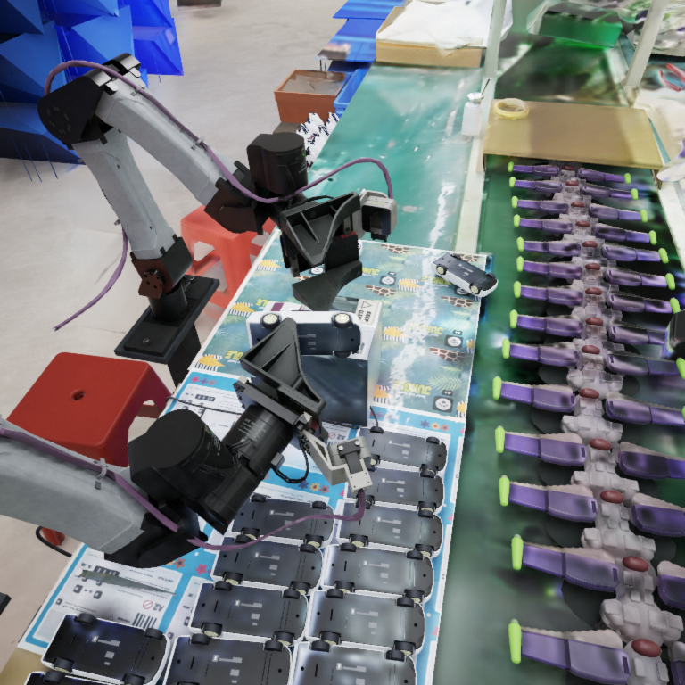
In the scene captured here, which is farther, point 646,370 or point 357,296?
point 357,296

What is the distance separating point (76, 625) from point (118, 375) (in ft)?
2.486

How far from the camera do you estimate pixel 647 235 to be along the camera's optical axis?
3.615 ft

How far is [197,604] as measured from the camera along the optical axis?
1.970 ft

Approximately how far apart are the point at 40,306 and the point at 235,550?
1.912 meters

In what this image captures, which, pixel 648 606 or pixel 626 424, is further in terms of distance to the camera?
pixel 626 424

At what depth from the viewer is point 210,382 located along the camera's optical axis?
88.0 centimetres

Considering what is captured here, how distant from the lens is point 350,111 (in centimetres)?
166.4

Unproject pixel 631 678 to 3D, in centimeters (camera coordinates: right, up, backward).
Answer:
(29.7, -34.6, -55.5)

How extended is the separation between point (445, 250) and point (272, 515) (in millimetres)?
683

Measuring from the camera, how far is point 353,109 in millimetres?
1673

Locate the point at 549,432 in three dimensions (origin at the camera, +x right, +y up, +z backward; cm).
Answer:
(30.6, -13.2, -79.4)

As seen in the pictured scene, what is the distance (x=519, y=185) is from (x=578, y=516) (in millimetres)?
844

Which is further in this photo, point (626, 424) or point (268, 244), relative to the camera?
point (268, 244)

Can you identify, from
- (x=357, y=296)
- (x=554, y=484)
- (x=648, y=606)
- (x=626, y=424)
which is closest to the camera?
(x=648, y=606)

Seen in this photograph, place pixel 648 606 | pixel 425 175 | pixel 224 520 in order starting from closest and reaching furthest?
pixel 224 520
pixel 648 606
pixel 425 175

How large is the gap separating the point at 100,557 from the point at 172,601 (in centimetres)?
11.6

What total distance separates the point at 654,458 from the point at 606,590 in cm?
20.3

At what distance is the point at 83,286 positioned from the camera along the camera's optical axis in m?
2.250

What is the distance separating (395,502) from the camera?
2.240 ft

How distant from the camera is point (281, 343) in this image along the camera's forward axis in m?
0.572

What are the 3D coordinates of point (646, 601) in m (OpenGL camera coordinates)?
(0.335, -0.286, -0.595)

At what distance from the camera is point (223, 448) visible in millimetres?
488
